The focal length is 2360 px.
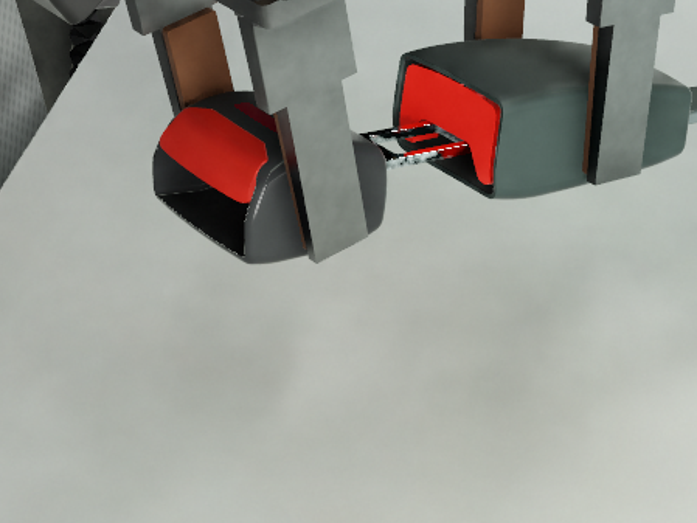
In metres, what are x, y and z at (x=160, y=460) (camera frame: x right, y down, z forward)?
(-0.050, 0.053, 0.626)

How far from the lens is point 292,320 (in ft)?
2.312

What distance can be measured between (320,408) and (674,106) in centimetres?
13.0

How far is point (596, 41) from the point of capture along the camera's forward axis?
628mm

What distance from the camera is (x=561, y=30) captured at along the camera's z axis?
95.7 centimetres

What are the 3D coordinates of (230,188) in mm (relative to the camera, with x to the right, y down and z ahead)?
(-30, -18, 592)

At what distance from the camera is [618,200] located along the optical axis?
0.799 meters

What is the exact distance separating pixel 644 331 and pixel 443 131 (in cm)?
10.3

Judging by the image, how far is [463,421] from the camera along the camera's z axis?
65.3 cm

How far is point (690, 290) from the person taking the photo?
73.7 cm

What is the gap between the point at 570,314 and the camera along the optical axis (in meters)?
0.717

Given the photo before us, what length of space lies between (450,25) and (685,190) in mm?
178

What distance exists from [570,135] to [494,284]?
105mm

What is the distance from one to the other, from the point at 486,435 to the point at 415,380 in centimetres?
3.6

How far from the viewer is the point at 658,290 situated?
73.5 centimetres

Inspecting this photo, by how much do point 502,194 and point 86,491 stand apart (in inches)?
5.33

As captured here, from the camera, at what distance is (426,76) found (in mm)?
650

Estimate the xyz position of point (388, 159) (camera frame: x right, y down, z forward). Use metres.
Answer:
(0.011, -0.027, 0.626)
